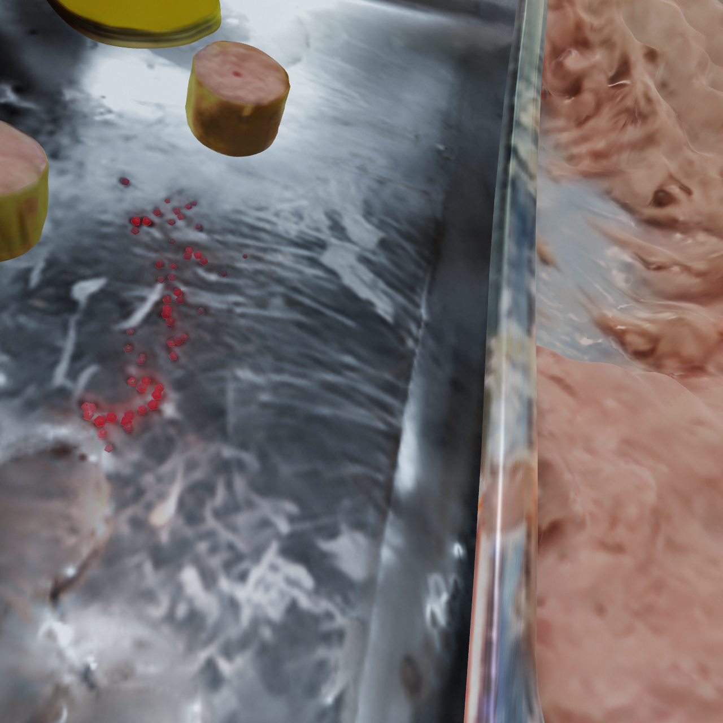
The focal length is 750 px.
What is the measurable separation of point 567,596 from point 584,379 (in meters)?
0.080

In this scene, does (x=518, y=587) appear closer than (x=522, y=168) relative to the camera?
Yes

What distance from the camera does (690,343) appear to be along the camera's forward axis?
0.951ft

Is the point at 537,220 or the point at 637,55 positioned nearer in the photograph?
the point at 537,220

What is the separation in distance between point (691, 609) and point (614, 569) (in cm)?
2.2

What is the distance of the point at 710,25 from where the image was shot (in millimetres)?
426

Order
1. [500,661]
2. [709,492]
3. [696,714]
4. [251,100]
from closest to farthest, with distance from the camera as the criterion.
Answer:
[500,661]
[696,714]
[709,492]
[251,100]

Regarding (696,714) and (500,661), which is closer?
(500,661)

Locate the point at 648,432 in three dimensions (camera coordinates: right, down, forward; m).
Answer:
(0.086, 0.021, 0.224)

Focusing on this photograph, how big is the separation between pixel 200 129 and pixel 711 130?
0.270 metres

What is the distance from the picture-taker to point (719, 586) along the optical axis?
196 mm

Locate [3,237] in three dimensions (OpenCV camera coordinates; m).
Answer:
(-0.111, -0.038, 0.232)

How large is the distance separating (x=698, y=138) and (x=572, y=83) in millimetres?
77

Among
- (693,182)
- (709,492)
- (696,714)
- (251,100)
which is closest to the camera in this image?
(696,714)

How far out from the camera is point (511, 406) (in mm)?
174

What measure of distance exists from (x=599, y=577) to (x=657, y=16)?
1.119 ft

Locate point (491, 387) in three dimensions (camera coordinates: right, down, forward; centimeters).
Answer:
(3.1, 0.6, 17.8)

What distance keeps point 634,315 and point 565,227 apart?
2.07 inches

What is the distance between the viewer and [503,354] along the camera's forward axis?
184 mm

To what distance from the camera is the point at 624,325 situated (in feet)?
1.000

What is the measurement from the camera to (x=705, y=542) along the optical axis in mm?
207

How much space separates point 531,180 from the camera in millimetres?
237

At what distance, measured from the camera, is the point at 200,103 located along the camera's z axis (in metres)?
0.292
